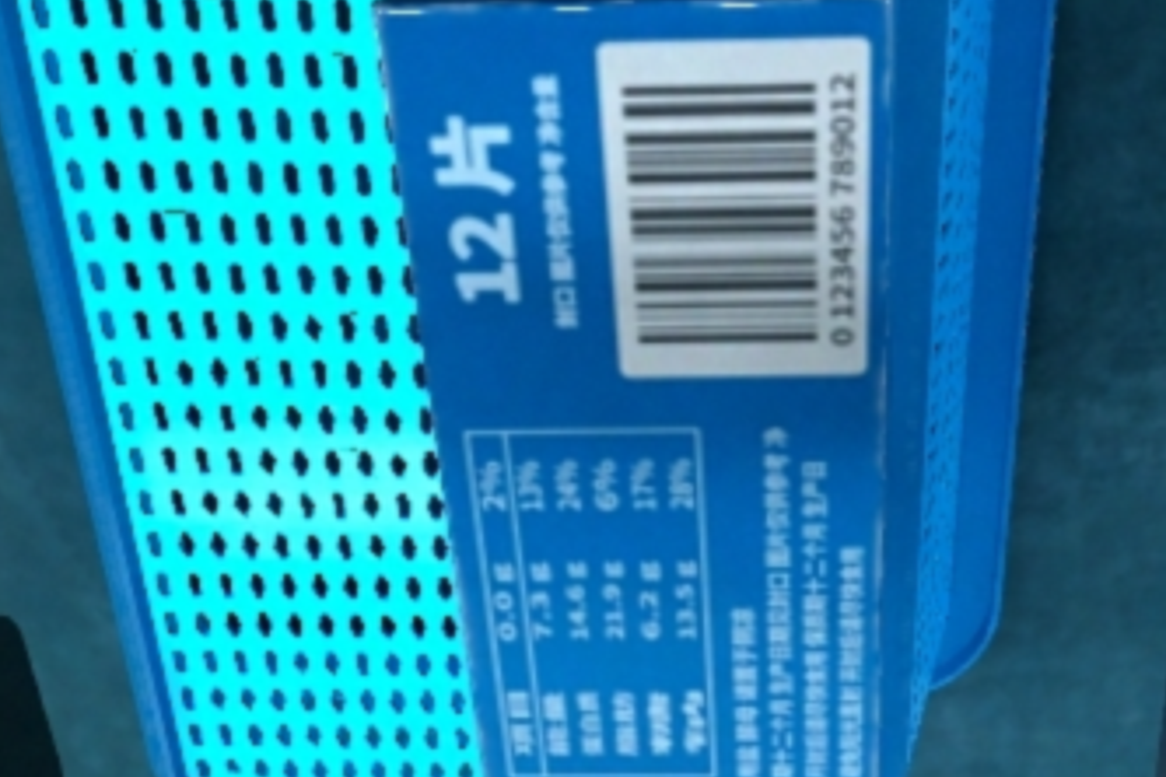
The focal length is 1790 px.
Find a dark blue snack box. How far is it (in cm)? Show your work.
Location: (705, 351)
Edge pixels: (427, 395), (885, 395)
Span in pixels = 885 - 427 = 458 px
True span ≈ 4.7 cm
Distance = focal length · true span / span in pixels = 1790 · 4.7 / 458 = 18.4 cm
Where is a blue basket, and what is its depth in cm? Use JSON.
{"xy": [208, 740], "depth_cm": 46.0}
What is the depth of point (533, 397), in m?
0.185
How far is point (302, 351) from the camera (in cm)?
40.1
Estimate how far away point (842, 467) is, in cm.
19.0
